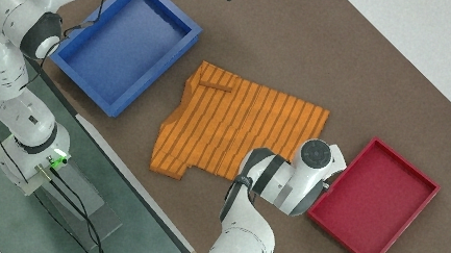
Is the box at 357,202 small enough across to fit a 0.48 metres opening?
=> yes
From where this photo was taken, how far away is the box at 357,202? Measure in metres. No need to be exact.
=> 2.3
